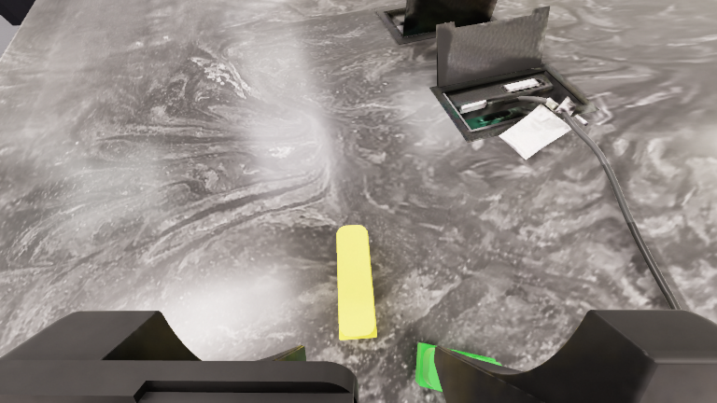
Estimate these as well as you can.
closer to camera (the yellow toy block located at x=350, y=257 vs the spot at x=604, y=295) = the yellow toy block located at x=350, y=257
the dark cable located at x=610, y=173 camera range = 11.8 inches
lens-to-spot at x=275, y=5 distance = 21.4 inches
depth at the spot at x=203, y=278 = 10.4 inches
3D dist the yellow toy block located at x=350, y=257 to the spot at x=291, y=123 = 9.7 inches
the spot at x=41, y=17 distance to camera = 20.7 inches
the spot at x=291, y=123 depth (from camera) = 14.6 inches
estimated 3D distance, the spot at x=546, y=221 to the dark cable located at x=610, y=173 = 4.1 inches
